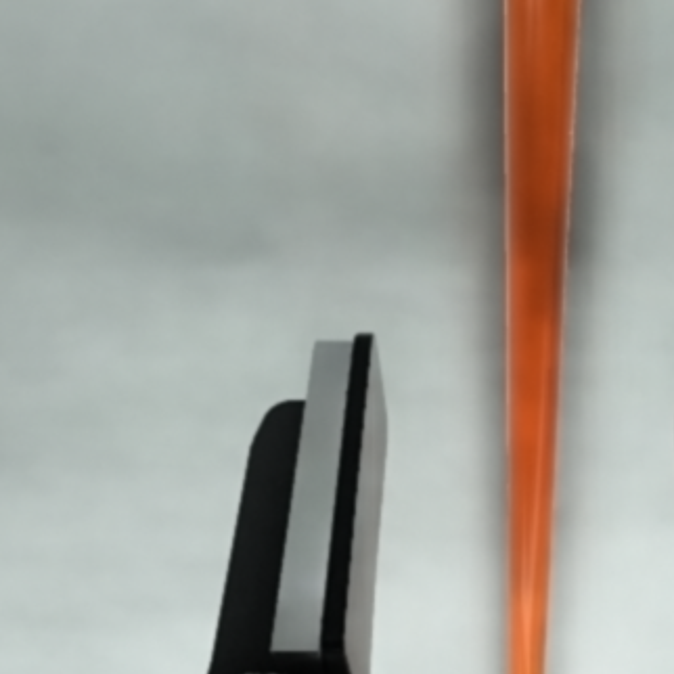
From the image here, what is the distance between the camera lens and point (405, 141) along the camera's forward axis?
136 millimetres

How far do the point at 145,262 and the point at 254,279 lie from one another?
15mm

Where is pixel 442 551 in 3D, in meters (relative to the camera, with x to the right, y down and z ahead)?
(0.021, 0.041, 0.221)

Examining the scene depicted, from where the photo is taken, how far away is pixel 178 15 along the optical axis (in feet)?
0.409

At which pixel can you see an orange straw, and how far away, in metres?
[536,114], 0.119 metres

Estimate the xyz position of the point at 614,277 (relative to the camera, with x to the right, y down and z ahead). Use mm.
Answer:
(39, -8, 152)

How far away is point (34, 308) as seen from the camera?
0.171 metres

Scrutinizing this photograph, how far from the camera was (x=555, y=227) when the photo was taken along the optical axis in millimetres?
134

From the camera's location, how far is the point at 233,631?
4.42 inches

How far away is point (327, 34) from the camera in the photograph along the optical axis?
124 mm

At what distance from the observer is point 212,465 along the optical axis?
0.202 metres

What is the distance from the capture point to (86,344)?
0.177 metres
